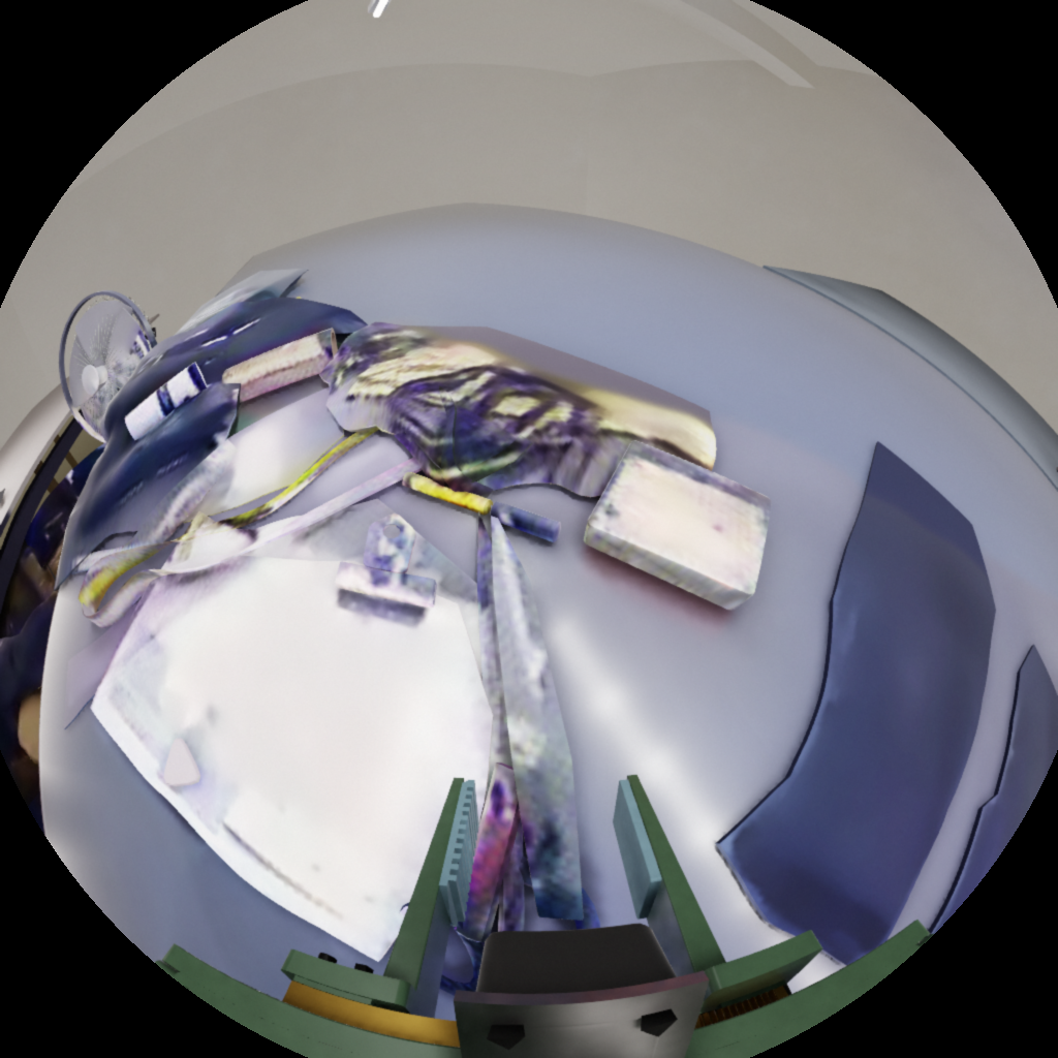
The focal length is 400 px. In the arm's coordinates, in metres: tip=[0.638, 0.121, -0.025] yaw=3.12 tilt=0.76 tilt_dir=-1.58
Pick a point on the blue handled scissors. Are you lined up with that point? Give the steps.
Blue handled scissors: pixel (522, 771)
Where the gripper would land if lowered vertically: (543, 804)
Offset right in the picture ≈ -0.009 m
Offset up in the picture ≈ 0.016 m
Picture right, in the arm's axes = (cos(yaw), sin(yaw)) = (cos(3.12), sin(3.12)) = (-1.000, 0.022)
Picture up, in the arm's axes = (-sin(yaw), cos(yaw)) = (-0.022, -1.000)
Move = offset right * picture right + offset up * picture up = -0.009 * (-1.000, 0.022) + 0.016 * (-0.022, -1.000) = (0.009, -0.016) m
Goal = tip + move = (0.638, 0.121) + (0.009, -0.016) = (0.647, 0.105) m
Distance to move = sqrt(0.009^2 + (-0.016)^2) = 0.018 m
Lined up (within 0.02 m)? 0.018 < 0.02, so yes
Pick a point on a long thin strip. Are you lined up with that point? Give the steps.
Long thin strip: pixel (167, 511)
Where the gripper would land if lowered vertically: (543, 804)
Offset right in the picture ≈ -0.334 m
Offset up in the picture ≈ 0.173 m
Picture right, in the arm's axes = (cos(yaw), sin(yaw)) = (cos(3.12), sin(3.12)) = (-1.000, 0.022)
Picture up, in the arm's axes = (-sin(yaw), cos(yaw)) = (-0.022, -1.000)
Move = offset right * picture right + offset up * picture up = -0.334 * (-1.000, 0.022) + 0.173 * (-0.022, -1.000) = (0.330, -0.180) m
Goal = tip + move = (0.638, 0.121) + (0.330, -0.180) = (0.968, -0.059) m
Distance to move = sqrt(0.330^2 + (-0.180)^2) = 0.376 m
Lined up (within 0.02 m)? 0.376 >= 0.02, so no
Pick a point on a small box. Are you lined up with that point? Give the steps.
Small box: pixel (672, 525)
Where the gripper would land if lowered vertically: (543, 804)
Offset right in the picture ≈ 0.079 m
Offset up in the picture ≈ 0.148 m
Picture right, in the arm's axes = (cos(yaw), sin(yaw)) = (cos(3.12), sin(3.12)) = (-1.000, 0.022)
Picture up, in the arm's axes = (-sin(yaw), cos(yaw)) = (-0.022, -1.000)
Move = offset right * picture right + offset up * picture up = 0.079 * (-1.000, 0.022) + 0.148 * (-0.022, -1.000) = (-0.082, -0.146) m
Goal = tip + move = (0.638, 0.121) + (-0.082, -0.146) = (0.556, -0.025) m
Distance to move = sqrt((-0.082)^2 + (-0.146)^2) = 0.167 m
Lined up (within 0.02 m)? 0.167 >= 0.02, so no
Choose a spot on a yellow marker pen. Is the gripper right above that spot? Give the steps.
Yellow marker pen: pixel (409, 480)
Where the gripper would land if lowered vertically: (543, 804)
Offset right in the picture ≈ -0.093 m
Offset up in the picture ≈ 0.203 m
Picture right, in the arm's axes = (cos(yaw), sin(yaw)) = (cos(3.12), sin(3.12)) = (-1.000, 0.022)
Picture up, in the arm's axes = (-sin(yaw), cos(yaw)) = (-0.022, -1.000)
Move = offset right * picture right + offset up * picture up = -0.093 * (-1.000, 0.022) + 0.203 * (-0.022, -1.000) = (0.089, -0.205) m
Goal = tip + move = (0.638, 0.121) + (0.089, -0.205) = (0.727, -0.084) m
Distance to move = sqrt(0.089^2 + (-0.205)^2) = 0.223 m
Lined up (within 0.02 m)? 0.223 >= 0.02, so no
